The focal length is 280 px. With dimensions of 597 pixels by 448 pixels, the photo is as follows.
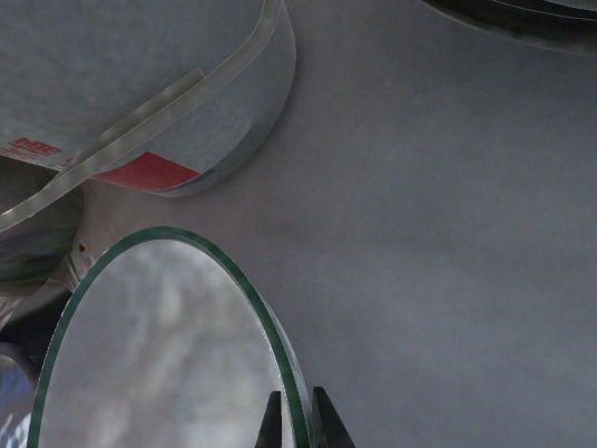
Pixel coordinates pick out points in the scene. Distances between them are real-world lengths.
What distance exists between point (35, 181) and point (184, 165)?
200 mm

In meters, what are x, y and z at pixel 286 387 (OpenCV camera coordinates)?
(-0.005, 0.047, 0.080)

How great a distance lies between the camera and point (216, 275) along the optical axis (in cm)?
14.7

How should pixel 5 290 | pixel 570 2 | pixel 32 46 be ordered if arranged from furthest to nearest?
pixel 5 290
pixel 570 2
pixel 32 46

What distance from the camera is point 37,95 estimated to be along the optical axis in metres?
0.110

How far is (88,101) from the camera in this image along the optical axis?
0.398 feet

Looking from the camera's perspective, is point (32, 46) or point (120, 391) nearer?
point (32, 46)

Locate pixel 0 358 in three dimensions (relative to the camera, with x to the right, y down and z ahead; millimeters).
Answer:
(-386, 173, 322)

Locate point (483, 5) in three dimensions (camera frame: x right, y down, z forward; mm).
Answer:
(75, -91, 127)

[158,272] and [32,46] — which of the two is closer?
[32,46]

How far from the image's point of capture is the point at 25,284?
11.09 inches

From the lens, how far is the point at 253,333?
0.518 feet

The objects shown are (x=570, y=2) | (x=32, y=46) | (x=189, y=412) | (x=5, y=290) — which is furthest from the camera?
(x=5, y=290)

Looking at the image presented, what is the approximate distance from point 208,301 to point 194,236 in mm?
71

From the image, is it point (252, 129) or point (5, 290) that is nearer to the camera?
point (252, 129)

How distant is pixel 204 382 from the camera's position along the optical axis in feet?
0.576

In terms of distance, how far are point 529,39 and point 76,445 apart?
302 mm

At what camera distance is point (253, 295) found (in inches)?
3.71

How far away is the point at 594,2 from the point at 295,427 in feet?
0.658

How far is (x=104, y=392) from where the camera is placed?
17.0cm

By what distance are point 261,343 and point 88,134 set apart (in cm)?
14.4

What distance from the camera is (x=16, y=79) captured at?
0.102 meters

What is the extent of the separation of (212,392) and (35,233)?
0.828 ft
